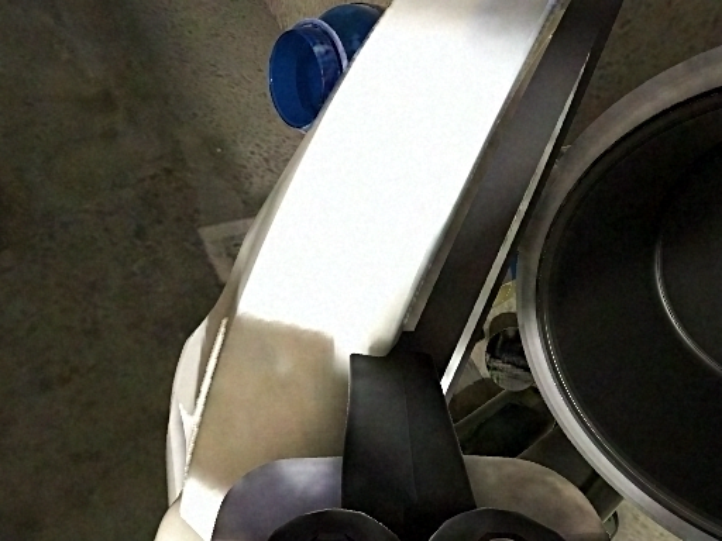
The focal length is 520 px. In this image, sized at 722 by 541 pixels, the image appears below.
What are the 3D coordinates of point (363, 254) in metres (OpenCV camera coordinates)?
(0.000, -0.002, 0.073)

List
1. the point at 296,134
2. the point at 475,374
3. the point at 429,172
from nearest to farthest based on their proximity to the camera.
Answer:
the point at 429,172 < the point at 475,374 < the point at 296,134

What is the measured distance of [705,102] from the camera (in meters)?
0.233

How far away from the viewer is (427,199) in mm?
72

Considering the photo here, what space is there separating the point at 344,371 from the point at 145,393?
44.0 centimetres

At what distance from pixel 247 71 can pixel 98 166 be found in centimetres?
26.7

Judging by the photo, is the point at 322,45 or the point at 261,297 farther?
the point at 322,45

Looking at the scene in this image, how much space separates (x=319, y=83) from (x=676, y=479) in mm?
378

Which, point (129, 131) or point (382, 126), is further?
point (129, 131)

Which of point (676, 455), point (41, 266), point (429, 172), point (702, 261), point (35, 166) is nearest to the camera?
point (429, 172)

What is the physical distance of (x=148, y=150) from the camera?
0.577 m

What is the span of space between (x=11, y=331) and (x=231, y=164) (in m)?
0.295

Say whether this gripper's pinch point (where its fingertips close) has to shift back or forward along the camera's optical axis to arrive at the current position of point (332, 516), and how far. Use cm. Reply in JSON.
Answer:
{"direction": "back", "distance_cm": 4.3}

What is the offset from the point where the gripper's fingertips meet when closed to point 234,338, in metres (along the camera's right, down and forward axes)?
(-0.024, -0.008, -0.003)

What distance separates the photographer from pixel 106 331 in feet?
1.530

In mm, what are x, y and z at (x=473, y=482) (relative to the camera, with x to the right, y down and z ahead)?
(11, 21, 52)

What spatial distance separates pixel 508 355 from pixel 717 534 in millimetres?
271

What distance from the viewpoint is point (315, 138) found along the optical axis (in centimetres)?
8.0

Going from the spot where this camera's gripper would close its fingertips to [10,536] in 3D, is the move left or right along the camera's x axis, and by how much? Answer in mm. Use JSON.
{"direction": "left", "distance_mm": 254}

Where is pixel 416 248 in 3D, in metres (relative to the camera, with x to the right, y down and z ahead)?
(0.008, -0.003, 0.071)

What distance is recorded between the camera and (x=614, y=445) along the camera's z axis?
0.313 m

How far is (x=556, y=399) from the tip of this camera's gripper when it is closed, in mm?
283

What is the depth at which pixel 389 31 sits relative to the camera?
0.083 meters

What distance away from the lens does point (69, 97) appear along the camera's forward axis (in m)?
0.559

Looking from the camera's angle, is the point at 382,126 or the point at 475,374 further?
the point at 475,374

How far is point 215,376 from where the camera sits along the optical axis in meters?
0.083
